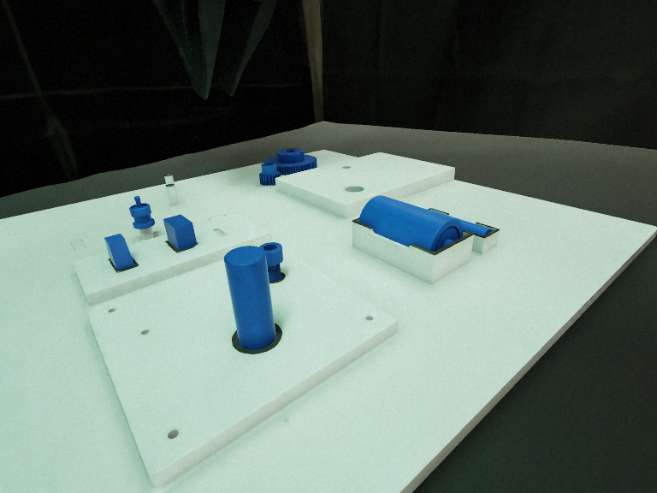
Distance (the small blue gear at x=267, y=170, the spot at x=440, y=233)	22.9 cm
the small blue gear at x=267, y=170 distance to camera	38.3 cm
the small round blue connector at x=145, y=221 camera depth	26.7 cm
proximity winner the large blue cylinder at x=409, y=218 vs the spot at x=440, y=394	the spot at x=440, y=394
